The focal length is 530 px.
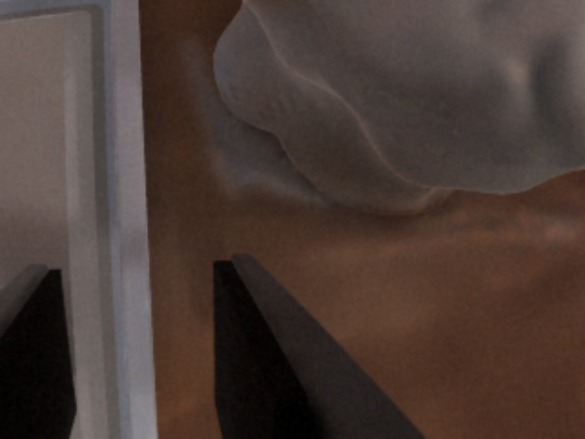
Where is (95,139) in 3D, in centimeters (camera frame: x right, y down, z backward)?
(-4.2, -1.9, -11.1)

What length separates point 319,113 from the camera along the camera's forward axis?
10.4 centimetres

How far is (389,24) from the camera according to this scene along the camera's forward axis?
0.075 meters

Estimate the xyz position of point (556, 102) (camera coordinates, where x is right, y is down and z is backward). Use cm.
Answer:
(4.6, -2.2, -8.4)

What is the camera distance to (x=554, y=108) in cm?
8.4

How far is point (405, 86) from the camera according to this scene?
0.076m

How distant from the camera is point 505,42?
0.276 feet

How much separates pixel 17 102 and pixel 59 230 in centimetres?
3.0

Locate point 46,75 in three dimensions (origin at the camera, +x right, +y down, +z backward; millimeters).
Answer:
(-50, -33, -103)

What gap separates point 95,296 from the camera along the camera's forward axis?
0.107 m

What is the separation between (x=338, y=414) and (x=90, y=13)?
0.110 m

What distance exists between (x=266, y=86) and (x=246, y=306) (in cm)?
5.7

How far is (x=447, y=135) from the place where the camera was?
8.0 centimetres

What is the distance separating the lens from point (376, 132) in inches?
3.35

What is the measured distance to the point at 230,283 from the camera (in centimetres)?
7.8
